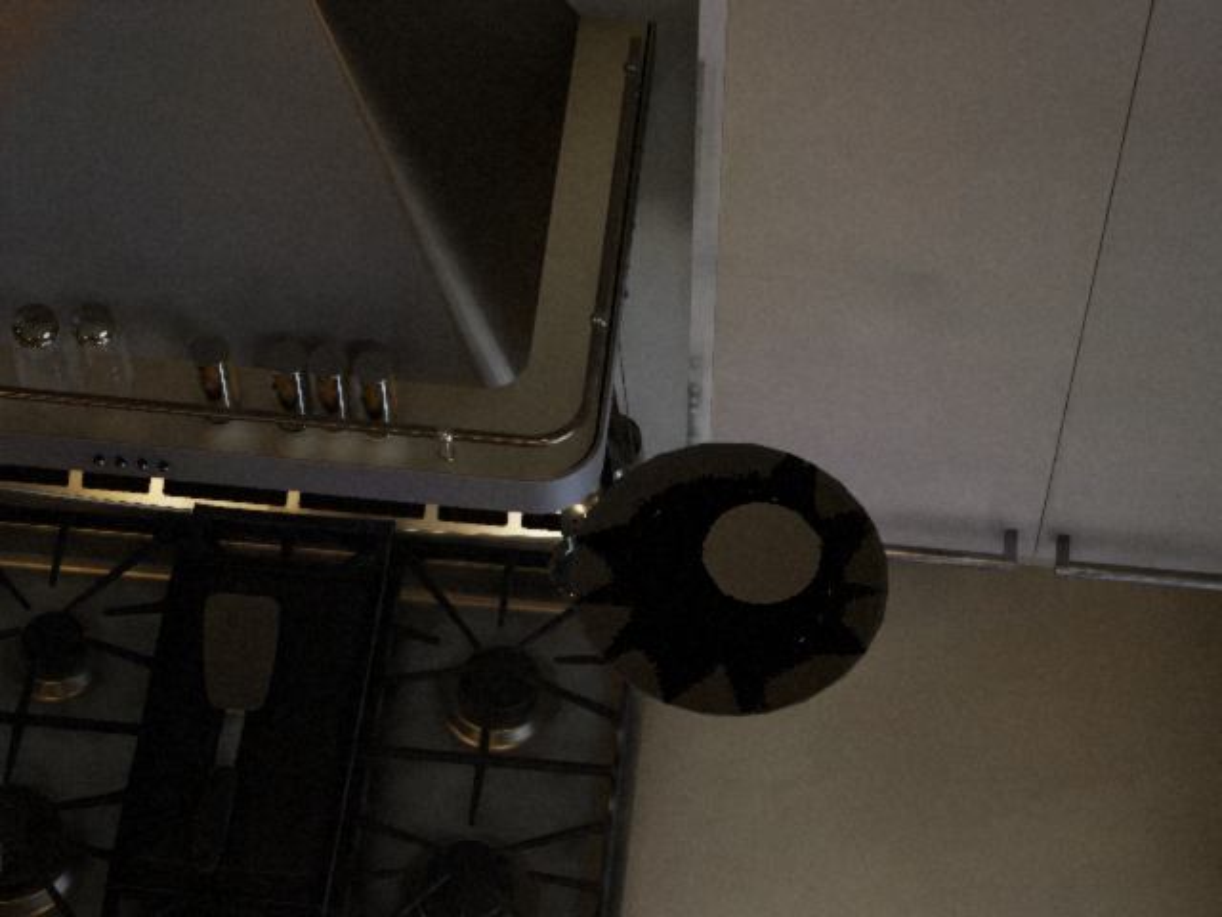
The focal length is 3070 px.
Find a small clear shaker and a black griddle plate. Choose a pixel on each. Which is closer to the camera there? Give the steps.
Small clear shaker: at (100, 375), depth ≈ 243.6 cm
Black griddle plate: at (287, 728), depth ≈ 315.1 cm
Depths: 243.6 < 315.1
Closer: small clear shaker
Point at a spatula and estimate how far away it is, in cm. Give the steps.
Location: (233, 635)
Opposite edges: (224, 842), (243, 594)
Size in pixels = √((243 - 224)² + (842 - 594)²) = 249 px
Actual size ≈ 25.9 cm
Depth = focal length × actual size / size in pixels = 3070 × 25.9 / 249 = 319.3 cm
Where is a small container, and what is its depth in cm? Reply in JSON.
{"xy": [323, 392], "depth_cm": 241.0}
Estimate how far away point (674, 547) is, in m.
1.448
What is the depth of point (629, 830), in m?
3.148
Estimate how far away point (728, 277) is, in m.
2.450
